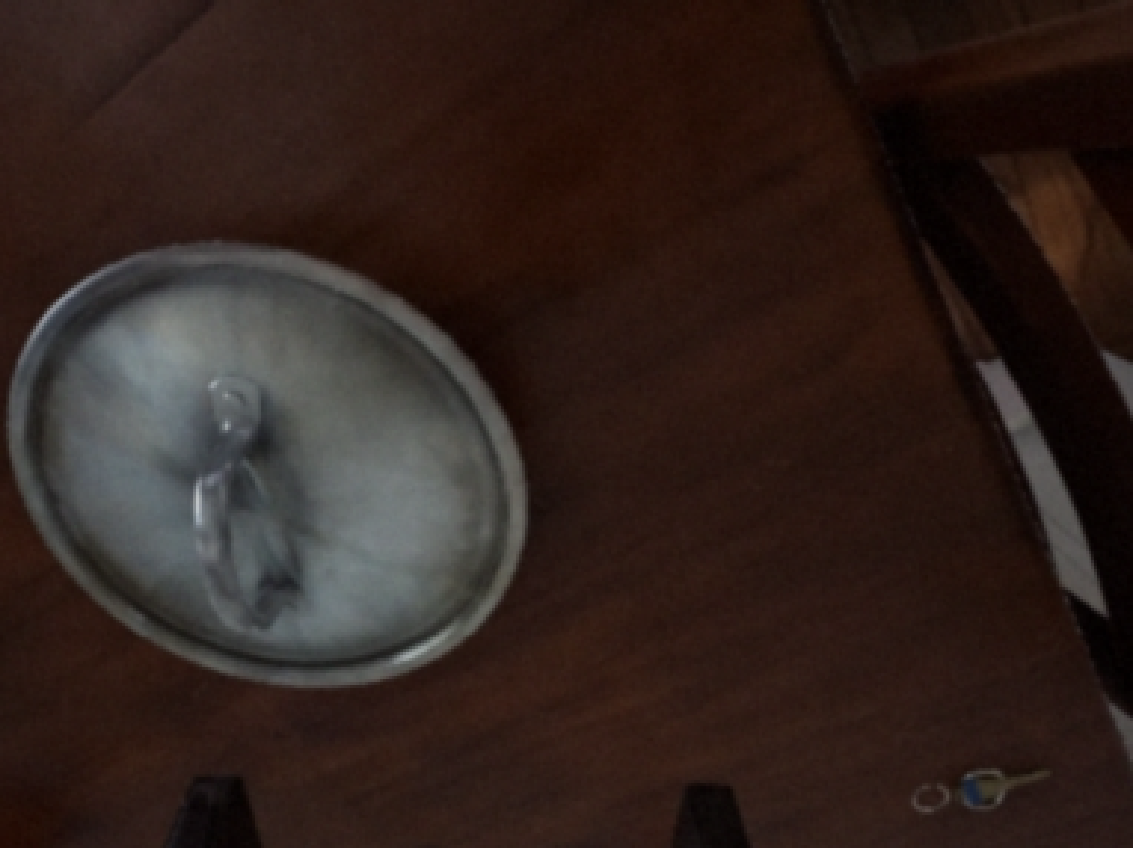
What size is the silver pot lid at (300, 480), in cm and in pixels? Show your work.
Real size ~ 18.9 cm
Endpoints: (27, 344), (506, 583)
Size in pixels = sqrt((506 - 27)**2 + (583 - 344)**2) = 535 px
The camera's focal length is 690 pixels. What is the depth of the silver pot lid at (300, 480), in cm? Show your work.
Depth = focal length * real size / size in pixels = 690 * 18.9 / 535 = 24.4 cm
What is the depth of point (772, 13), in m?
0.212
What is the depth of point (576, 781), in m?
0.372
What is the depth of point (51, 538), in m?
0.272
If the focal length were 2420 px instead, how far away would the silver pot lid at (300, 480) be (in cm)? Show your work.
Depth = focal length * real size / size in pixels = 2420 * 18.9 / 535 = 85.5 cm
